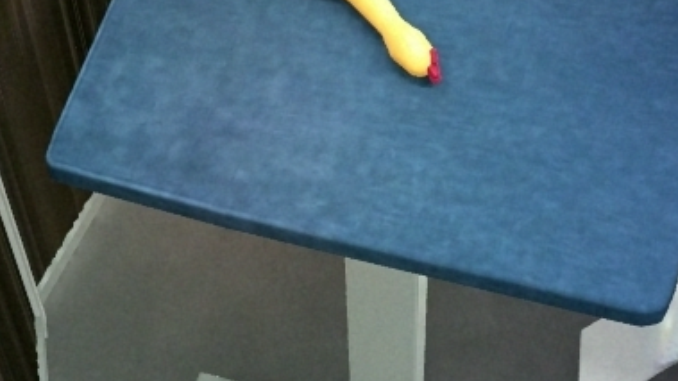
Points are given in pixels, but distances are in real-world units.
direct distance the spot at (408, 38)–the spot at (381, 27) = 0.1 feet.
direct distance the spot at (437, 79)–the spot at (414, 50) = 0.1 feet.
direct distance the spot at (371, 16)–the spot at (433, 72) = 0.3 feet.
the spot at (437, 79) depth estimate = 5.9 feet.
